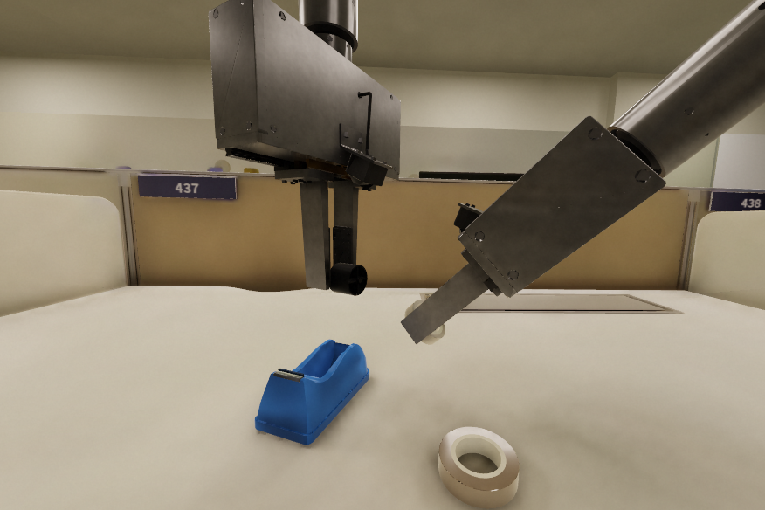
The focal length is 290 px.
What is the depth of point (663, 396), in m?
0.282
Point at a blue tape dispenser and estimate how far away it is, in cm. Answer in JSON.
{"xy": [294, 410], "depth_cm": 21.6}
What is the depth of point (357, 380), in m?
0.279
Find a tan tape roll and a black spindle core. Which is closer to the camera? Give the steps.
Tan tape roll: pixel (472, 494), depth ~ 16.8 cm
Black spindle core: pixel (349, 281), depth ~ 24.0 cm
Depths: 16.8 < 24.0
Closer to the camera: tan tape roll
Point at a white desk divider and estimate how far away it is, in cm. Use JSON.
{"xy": [759, 251], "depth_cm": 59.8}
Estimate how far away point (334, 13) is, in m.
0.216
